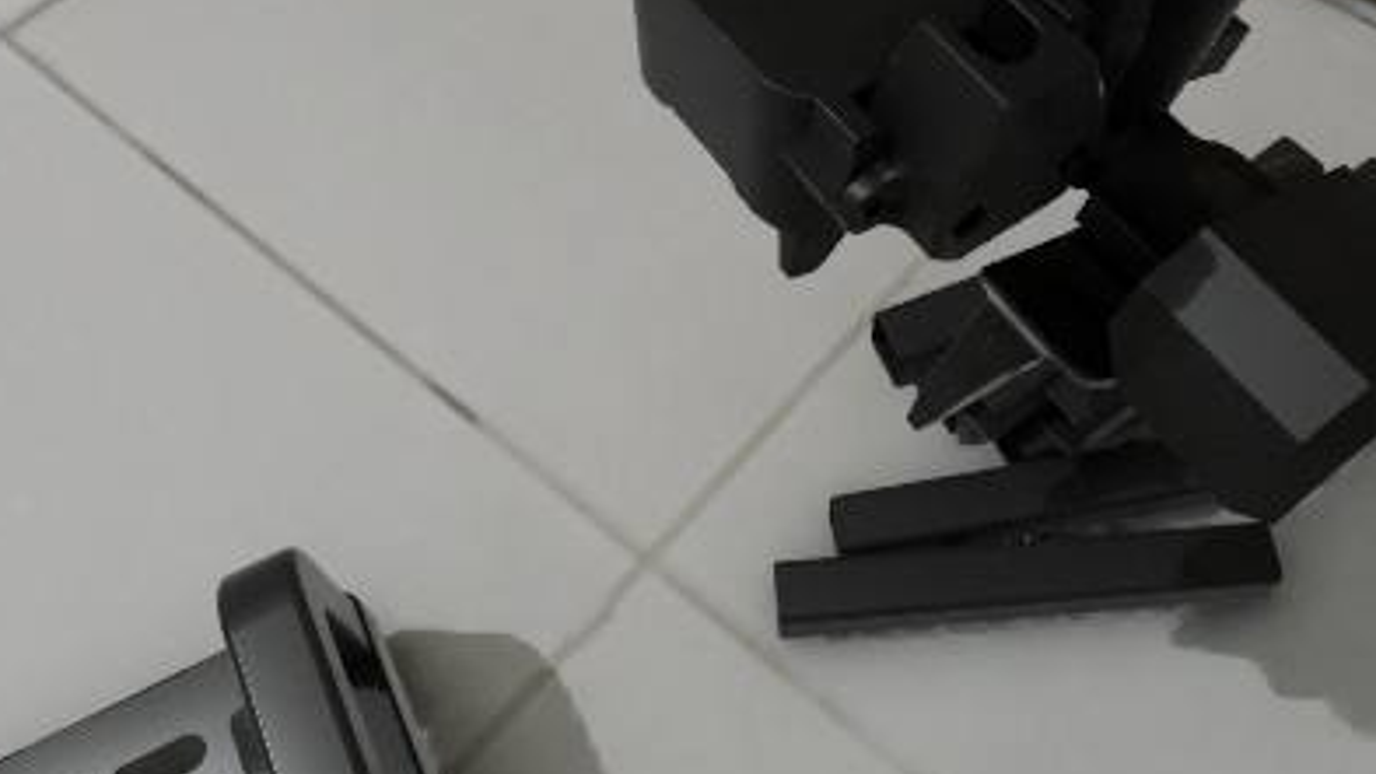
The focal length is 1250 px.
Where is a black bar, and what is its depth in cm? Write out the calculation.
Position in the image: (1059, 590)
Edge pixels: (777, 600), (1277, 558)
Apparent size = sqrt((1277 - 777)**2 + (600 - 558)**2) = 502 px
Real size ~ 17.0 cm
Depth = focal length * real size / apparent size = 1250 * 17.0 / 502 = 42.3 cm
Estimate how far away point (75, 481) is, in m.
0.462
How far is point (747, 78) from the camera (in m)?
0.163
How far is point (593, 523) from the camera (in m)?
0.455
